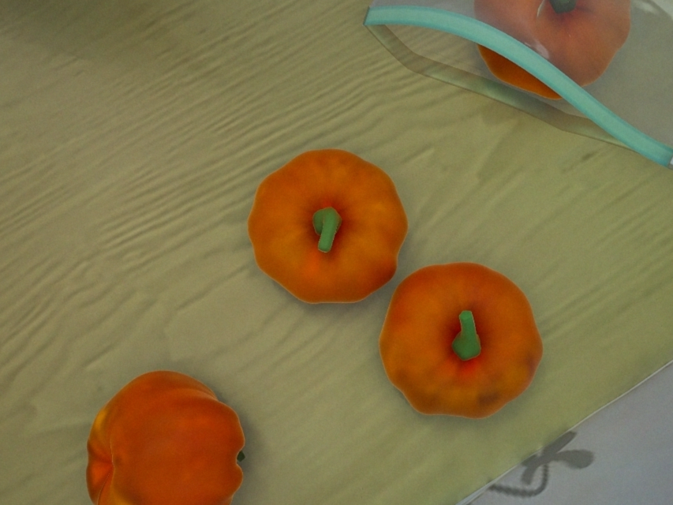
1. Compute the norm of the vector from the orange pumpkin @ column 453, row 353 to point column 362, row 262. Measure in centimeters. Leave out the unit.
6.3
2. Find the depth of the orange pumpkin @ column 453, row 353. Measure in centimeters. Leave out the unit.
34.7
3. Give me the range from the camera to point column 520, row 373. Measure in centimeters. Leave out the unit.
34.4
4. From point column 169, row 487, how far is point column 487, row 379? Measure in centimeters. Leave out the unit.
15.6
